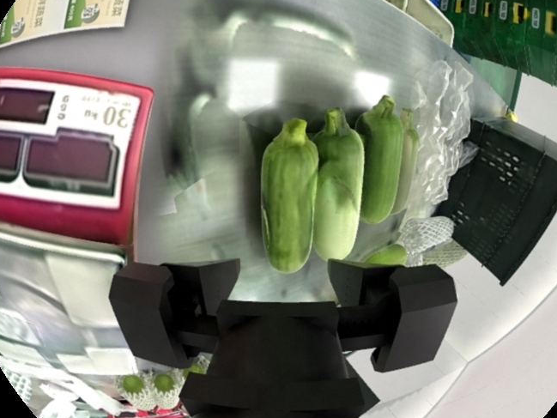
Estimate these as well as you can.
If I'm looking through this camera, how far away is the tall dark crate at <528, 170>? I need it in centimetres. Answer in JSON.
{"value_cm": 33.1}
Can you tell me whether the spot at <429, 294> or the clear wrap at <452, 102> is closer to the camera? Answer in JSON.
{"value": "spot at <429, 294>"}
Is the spot at <99, 132> in front of the netted courgette at <131, 384>, as seen from the camera? Answer in JSON.
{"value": true}
nearer the camera? the spot at <402, 271> or the spot at <220, 297>
Answer in JSON.
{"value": "spot at <402, 271>"}
So how far is the spot at <220, 297> from the netted courgette at <131, 384>? I need it in centimetres. Answer in JSON.
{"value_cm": 48.6}
distance from camera to the spot at <227, 264>? I need it in centimetres. Answer in JSON.
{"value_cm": 15.9}
How far from the tall dark crate at <528, 170> is the clear wrap at <452, 102>? I need it in centimetres. Answer in JSON.
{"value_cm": 29.6}
